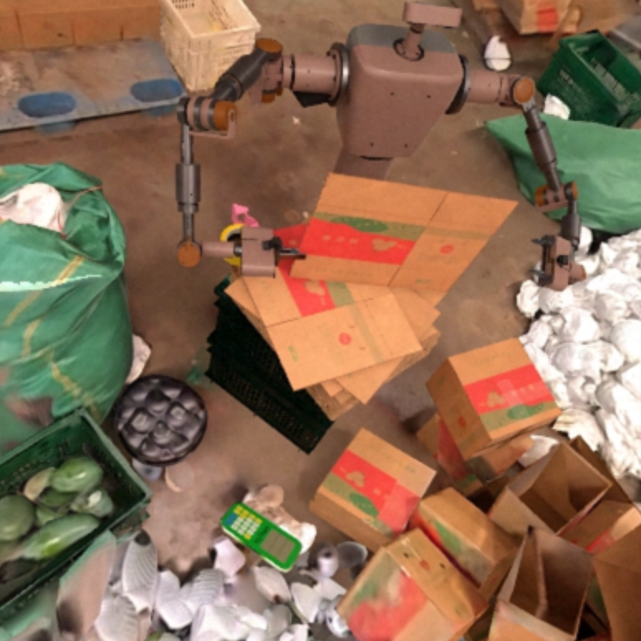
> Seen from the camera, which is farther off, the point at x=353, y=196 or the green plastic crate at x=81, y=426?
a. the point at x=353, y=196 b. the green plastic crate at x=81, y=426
b
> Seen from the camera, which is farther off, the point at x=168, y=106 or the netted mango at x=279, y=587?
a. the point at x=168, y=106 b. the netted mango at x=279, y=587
a
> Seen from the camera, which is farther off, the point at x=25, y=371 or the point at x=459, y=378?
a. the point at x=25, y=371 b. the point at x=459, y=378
b
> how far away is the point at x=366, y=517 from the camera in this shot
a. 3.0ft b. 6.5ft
b
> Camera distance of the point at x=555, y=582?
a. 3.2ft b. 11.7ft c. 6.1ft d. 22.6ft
c
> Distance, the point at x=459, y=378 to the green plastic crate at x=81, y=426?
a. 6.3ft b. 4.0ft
b
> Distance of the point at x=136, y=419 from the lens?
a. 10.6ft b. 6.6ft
b
